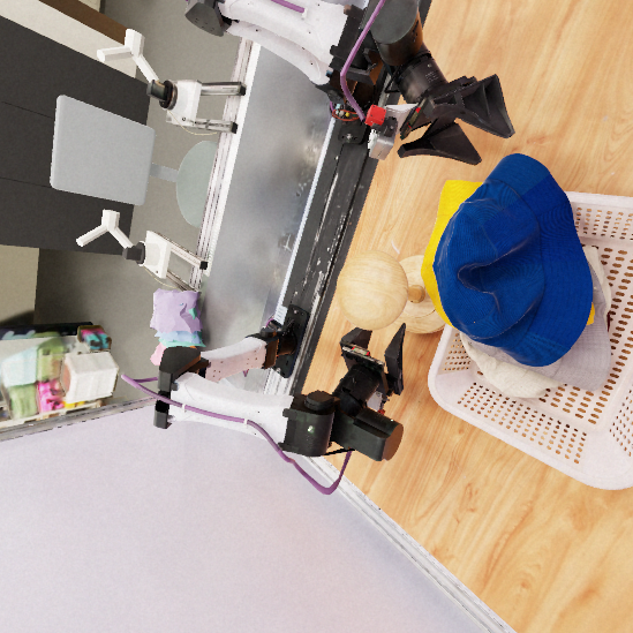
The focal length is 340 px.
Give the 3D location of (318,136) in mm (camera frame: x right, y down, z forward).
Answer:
(2, -457, 837)

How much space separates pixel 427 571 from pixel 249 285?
0.82 metres

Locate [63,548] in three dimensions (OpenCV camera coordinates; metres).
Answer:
(-0.439, 0.399, 0.576)

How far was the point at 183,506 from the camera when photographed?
72.3cm

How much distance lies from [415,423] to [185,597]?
1.684 ft

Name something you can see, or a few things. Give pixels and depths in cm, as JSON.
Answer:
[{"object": "blue hat", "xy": [540, 288], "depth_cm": 46.1}, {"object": "cream hat", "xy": [507, 382], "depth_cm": 56.8}, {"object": "white plastic basket", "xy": [623, 471], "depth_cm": 45.3}]

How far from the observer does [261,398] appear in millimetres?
515

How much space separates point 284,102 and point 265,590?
3.688 feet

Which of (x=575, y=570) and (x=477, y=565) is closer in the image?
(x=575, y=570)

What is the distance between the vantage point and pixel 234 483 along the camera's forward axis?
82.2 cm

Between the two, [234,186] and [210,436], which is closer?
[210,436]

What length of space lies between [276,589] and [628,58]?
1.02 meters

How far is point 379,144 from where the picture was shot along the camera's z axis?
465 millimetres

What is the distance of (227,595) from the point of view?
1.976 ft

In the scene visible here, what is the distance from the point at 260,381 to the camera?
3.328 ft

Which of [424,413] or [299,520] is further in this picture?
[299,520]

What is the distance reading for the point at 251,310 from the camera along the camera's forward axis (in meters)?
1.02

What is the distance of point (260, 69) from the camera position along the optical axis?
960 millimetres
